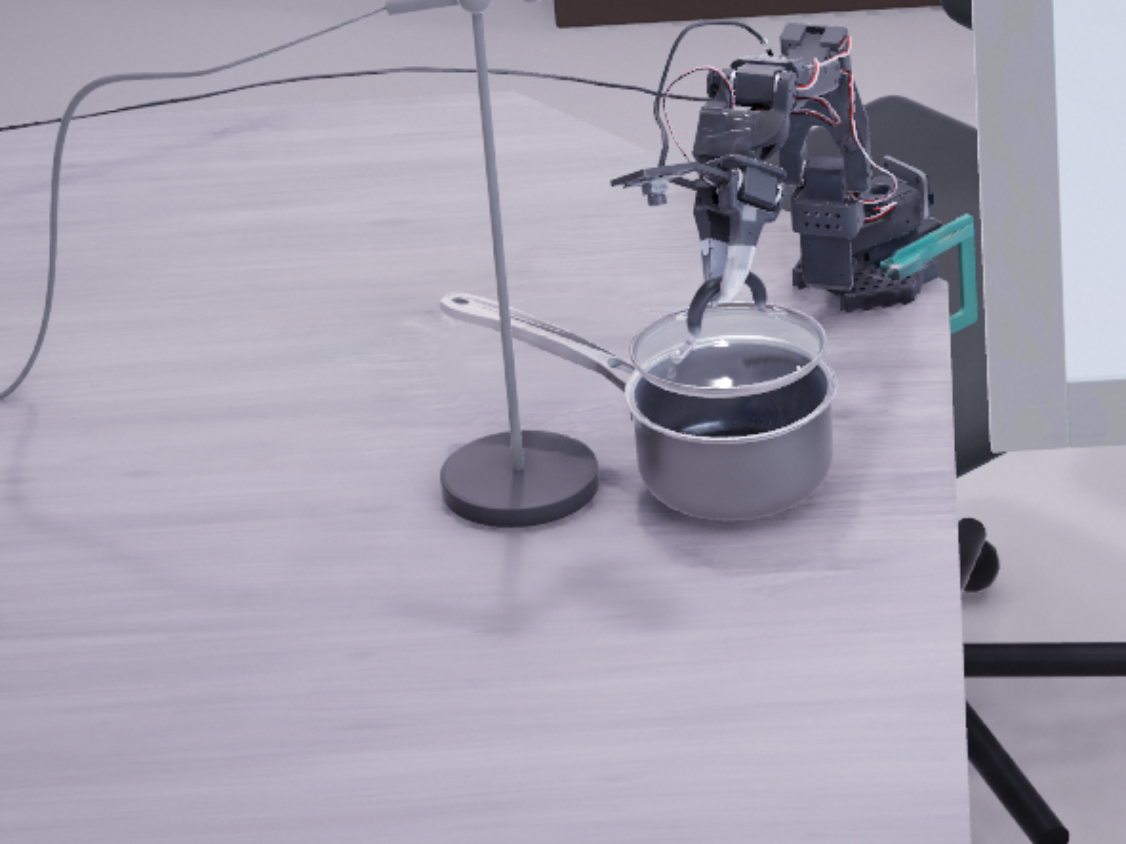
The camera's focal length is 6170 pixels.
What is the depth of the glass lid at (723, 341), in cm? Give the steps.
Real size ≈ 8.7 cm
Opposite edges: (692, 299), (761, 392)
Apparent size = √((761 − 692)² + (392 − 299)²) = 116 px
Depth = focal length × real size / apparent size = 6170 × 8.7 / 116 = 462.7 cm
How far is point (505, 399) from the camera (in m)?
4.72
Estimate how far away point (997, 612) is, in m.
5.82
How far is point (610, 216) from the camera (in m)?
4.97
